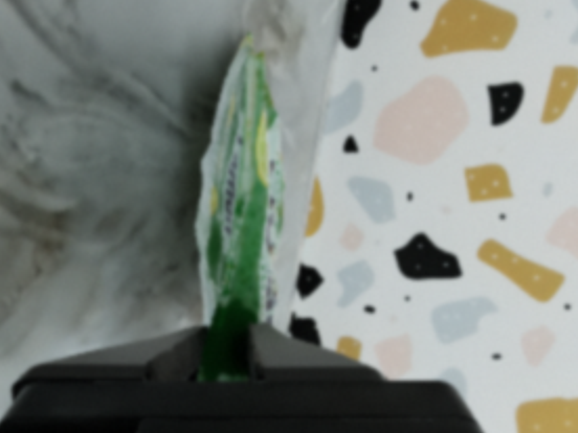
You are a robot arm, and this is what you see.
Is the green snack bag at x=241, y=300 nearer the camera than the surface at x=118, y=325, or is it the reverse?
The green snack bag at x=241, y=300.

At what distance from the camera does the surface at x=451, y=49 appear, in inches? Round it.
~13 inches.

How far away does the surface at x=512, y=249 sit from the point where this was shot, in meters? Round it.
~0.34 meters.

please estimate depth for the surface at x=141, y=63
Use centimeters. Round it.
~20 centimeters.

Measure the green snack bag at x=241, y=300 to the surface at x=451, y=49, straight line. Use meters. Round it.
~0.26 meters.

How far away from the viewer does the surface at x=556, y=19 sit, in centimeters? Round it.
~31 centimeters.

